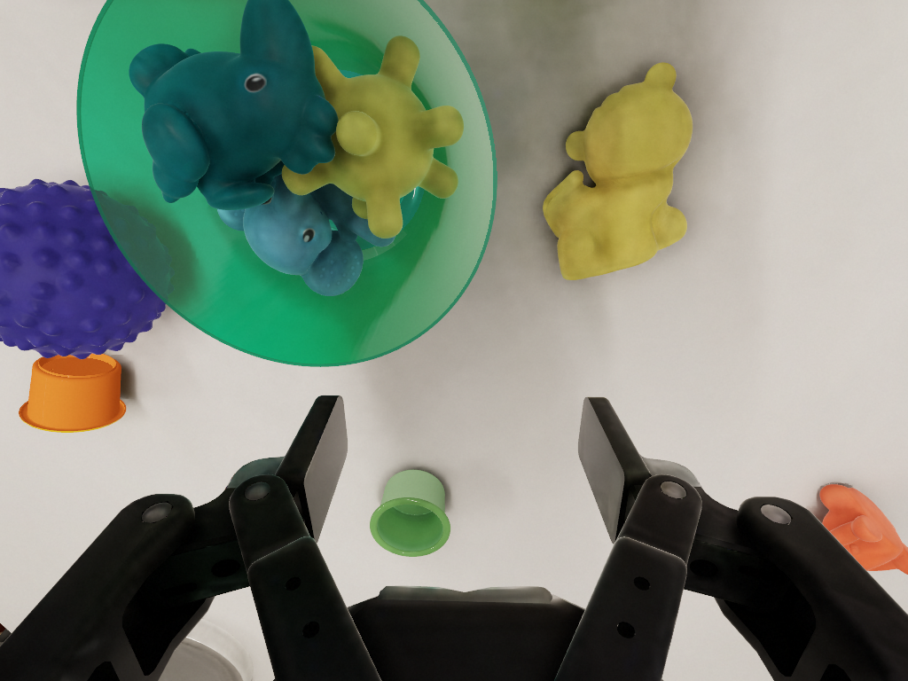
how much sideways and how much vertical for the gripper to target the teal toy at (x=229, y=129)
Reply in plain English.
Go 78 mm left and 82 mm up.
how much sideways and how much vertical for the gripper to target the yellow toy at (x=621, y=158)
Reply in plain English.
Go 73 mm right and 70 mm up.
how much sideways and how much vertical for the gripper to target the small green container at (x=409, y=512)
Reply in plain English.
Go 36 mm left and 180 mm down.
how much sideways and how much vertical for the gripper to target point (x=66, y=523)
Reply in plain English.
Go 312 mm left and 205 mm down.
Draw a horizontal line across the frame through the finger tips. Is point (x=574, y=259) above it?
Yes.
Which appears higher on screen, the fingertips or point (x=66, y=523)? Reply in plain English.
The fingertips are higher in the photo.
